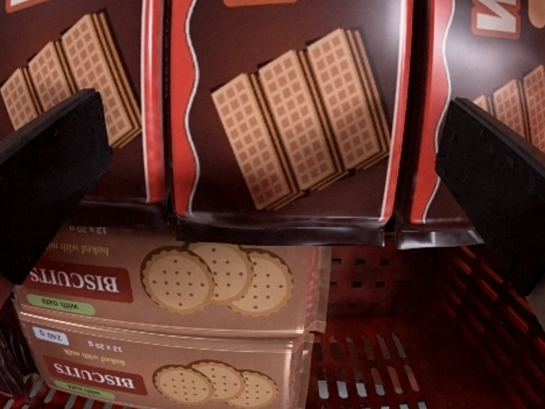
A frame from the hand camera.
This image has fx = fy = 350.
Input: How much farther into the scene does the biscuit pack at (240, 393) lie than point (137, 67)? Round it. Don't use digits.
Output: ten centimetres
Input: How much farther into the scene does point (219, 359) lie than point (530, 4)? Round it. Don't use digits.
Output: ten centimetres
Input: How much farther into the scene does point (86, 231) lie than point (2, 30)? Round it. Don't use digits.
Output: eight centimetres
Input: Which one is less deep in the scene, the dark red snack box at (296, 99) or point (403, 230)?
Output: the dark red snack box at (296, 99)
Input: Say how far point (530, 4) is from the biscuit pack at (240, 393). Round it. Don't use digits.
Output: twenty-six centimetres
